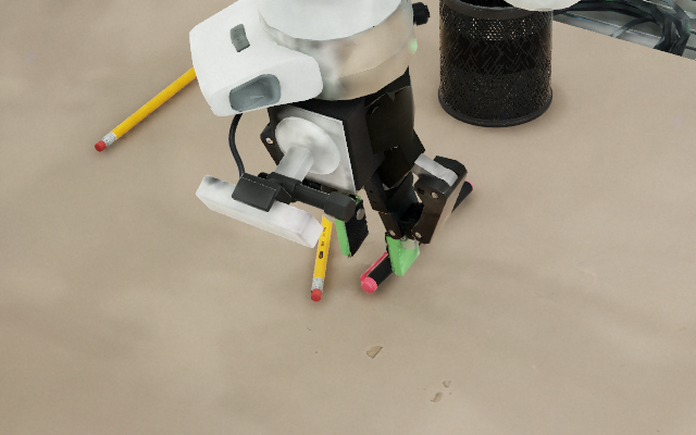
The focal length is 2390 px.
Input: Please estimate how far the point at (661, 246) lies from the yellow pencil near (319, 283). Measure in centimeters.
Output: 23
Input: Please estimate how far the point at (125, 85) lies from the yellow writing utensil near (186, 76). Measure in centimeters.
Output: 5
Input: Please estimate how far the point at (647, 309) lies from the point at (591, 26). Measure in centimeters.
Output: 60
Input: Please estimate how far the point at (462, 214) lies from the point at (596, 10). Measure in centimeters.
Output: 53
